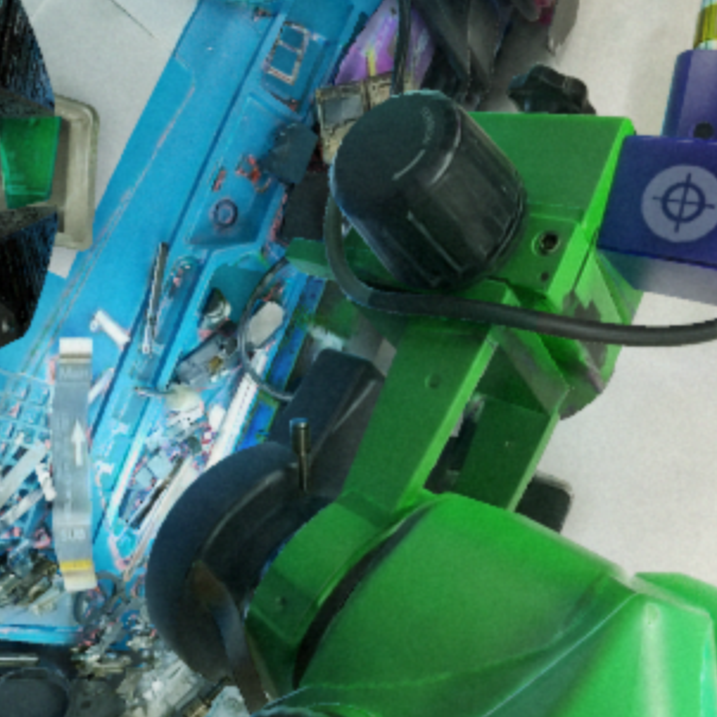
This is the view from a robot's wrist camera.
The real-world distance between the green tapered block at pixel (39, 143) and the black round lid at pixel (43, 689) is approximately 0.259 m.
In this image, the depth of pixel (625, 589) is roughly 0.138 m.
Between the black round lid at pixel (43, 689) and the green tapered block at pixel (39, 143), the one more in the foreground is the green tapered block.
